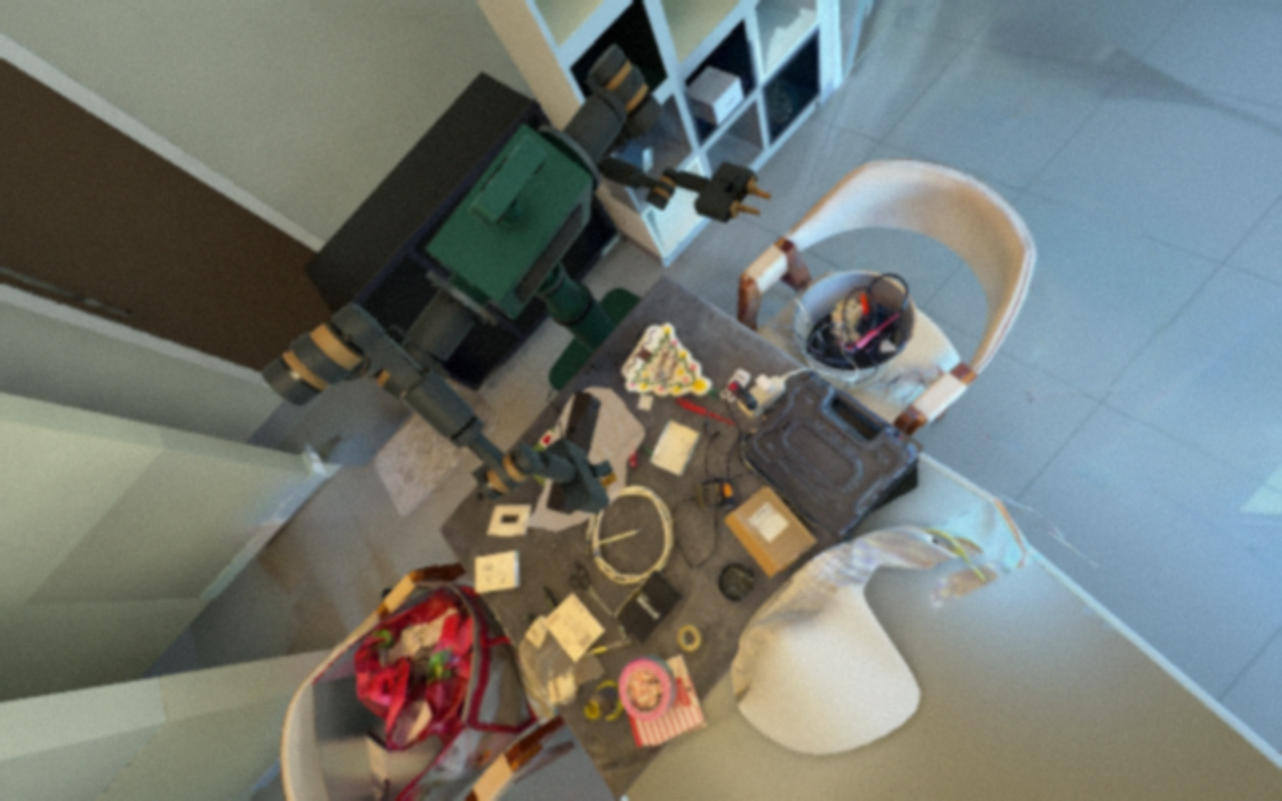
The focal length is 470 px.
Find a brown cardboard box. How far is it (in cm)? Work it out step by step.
Pixel: (788, 539)
Edge pixels: (747, 549), (792, 512)
Apparent span = sqrt((792 - 747)^2 + (549 - 512)^2) = 58 px
Actual span ≈ 11.8 cm
Depth = focal length * actual span / apparent span = 470 * 11.8 / 58 = 95.6 cm
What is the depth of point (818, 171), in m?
2.086
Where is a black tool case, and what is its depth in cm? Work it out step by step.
Pixel: (854, 473)
Edge pixels: (776, 404), (883, 498)
Apparent span = sqrt((883 - 776)^2 + (498 - 404)^2) = 142 px
Actual span ≈ 26.5 cm
Depth = focal length * actual span / apparent span = 470 * 26.5 / 142 = 87.7 cm
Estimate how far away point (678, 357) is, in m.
1.186
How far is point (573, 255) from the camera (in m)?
2.170
